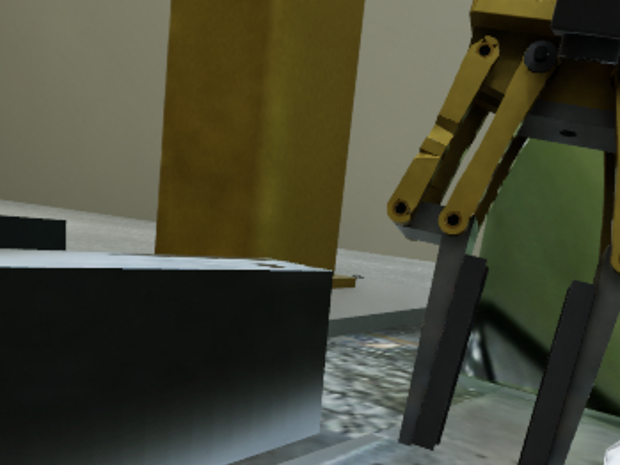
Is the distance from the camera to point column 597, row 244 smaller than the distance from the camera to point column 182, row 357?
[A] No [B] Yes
[A]
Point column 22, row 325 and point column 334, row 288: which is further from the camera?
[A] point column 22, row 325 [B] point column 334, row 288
[B]
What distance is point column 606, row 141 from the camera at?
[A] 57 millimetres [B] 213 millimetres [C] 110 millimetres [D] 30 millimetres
[B]
